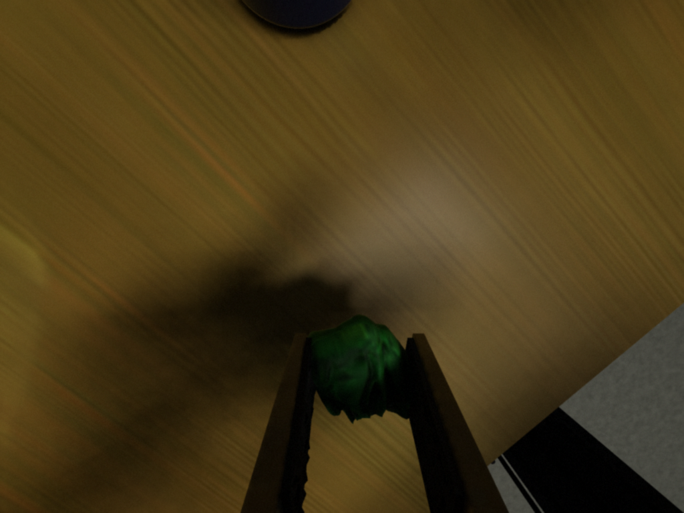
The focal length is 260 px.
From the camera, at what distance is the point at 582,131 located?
0.460ft

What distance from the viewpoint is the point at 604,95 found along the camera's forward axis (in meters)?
0.138

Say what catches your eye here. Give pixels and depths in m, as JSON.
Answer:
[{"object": "green crumpled paper", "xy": [349, 379], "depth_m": 0.083}]

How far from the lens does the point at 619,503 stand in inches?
14.46

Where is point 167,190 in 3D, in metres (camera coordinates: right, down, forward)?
(-0.093, -0.035, 0.136)

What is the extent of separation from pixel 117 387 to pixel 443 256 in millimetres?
209

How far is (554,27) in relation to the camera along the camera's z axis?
0.131 meters

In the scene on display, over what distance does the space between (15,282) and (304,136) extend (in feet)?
0.584

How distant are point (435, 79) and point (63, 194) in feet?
0.669

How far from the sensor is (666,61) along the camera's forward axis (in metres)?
0.136

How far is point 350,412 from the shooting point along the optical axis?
9.0 cm

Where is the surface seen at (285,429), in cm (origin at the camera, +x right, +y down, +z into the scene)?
(-1.4, 4.2, 6.2)

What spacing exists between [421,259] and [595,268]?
107 mm

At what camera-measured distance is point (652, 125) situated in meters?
0.141

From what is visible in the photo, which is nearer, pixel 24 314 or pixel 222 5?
pixel 222 5

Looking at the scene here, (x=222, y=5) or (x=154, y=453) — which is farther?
(x=154, y=453)

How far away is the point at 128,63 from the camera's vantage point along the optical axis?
12.6cm
